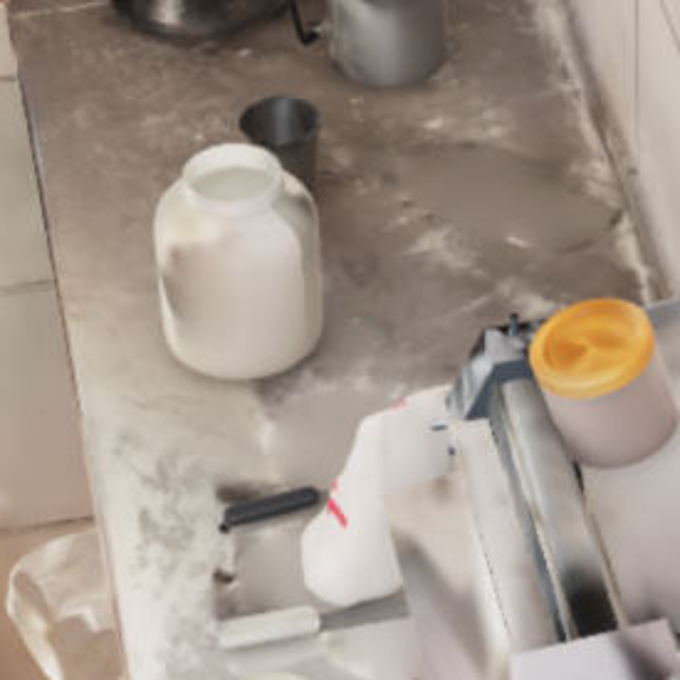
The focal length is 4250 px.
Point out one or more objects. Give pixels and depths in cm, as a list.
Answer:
- translucent white plastic jar (233, 278): 388.8 cm
- metal mug (416, 33): 429.2 cm
- canister (651, 414): 352.7 cm
- black handled knife (243, 518): 381.4 cm
- white handled utensil (265, 626): 369.5 cm

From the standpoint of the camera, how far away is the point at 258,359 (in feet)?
12.967

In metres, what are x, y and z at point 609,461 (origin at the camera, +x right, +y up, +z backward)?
(0.225, -0.101, -3.545)

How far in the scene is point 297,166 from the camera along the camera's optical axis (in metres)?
4.128

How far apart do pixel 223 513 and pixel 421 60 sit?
689mm

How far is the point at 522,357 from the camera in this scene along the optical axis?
3583 mm

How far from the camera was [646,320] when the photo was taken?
3.520m

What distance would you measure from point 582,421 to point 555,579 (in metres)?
0.174

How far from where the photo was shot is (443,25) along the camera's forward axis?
432.7 cm

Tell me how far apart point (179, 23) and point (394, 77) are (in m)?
0.243

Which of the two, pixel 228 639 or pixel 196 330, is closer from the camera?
pixel 228 639

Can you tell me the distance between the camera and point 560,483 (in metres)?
3.491

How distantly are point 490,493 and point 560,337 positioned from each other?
142mm

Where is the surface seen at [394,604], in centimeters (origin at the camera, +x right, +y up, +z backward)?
(4.8, -23.3, -373.1)

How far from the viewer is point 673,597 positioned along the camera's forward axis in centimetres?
342.1

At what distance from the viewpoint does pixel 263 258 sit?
388.3 cm
